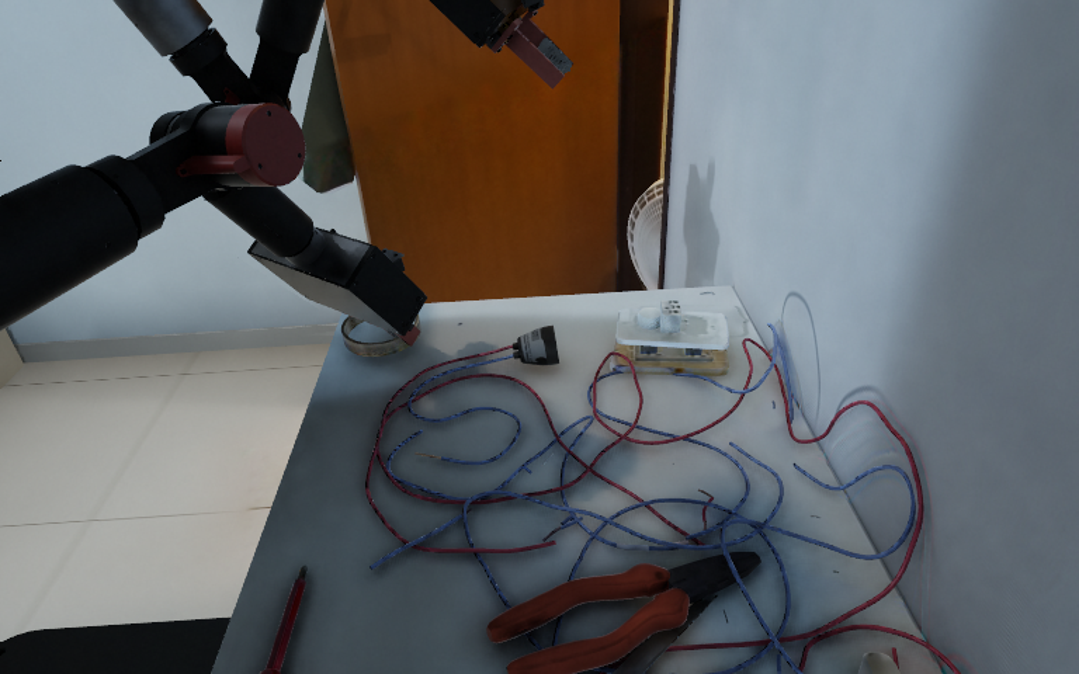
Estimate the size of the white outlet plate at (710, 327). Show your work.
Real span ≈ 10.9 cm
Edges: (618, 321), (727, 327)
Span in the image = √((727 - 618)² + (327 - 321)²) = 109 px
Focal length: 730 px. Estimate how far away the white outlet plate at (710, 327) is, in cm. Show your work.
Distance = focal length · real span / span in the image = 730 · 10.9 / 109 = 73.0 cm
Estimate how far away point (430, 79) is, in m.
1.568
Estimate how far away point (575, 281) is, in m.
2.019
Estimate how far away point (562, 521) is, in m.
0.564
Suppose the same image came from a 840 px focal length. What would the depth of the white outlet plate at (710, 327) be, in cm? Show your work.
Distance = focal length · real span / span in the image = 840 · 10.9 / 109 = 84.0 cm
